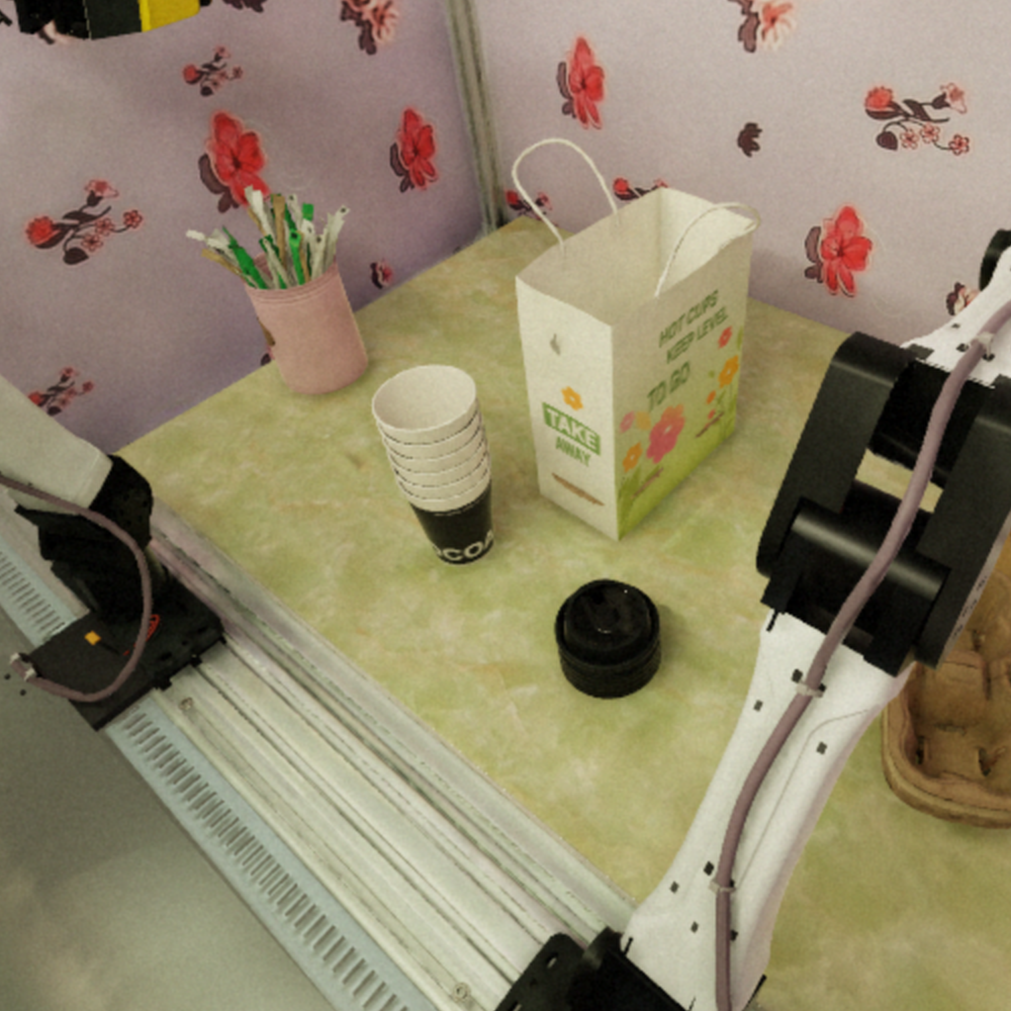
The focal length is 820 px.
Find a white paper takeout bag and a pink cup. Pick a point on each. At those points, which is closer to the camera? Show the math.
White paper takeout bag: pixel (619, 332), depth ≈ 65.0 cm
Pink cup: pixel (328, 346), depth ≈ 98.2 cm
Depths: 65.0 < 98.2
Answer: white paper takeout bag
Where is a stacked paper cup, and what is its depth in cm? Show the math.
Pixel: (421, 413)
Edge pixels: (372, 405), (475, 405)
Span in the image = 475 - 372 = 103 px
True span ≈ 9.2 cm
Distance from the camera = focal length · true span / span in the image = 820 · 9.2 / 103 = 73.2 cm
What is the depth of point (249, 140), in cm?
101.8
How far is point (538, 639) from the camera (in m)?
0.744
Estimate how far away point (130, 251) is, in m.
0.961
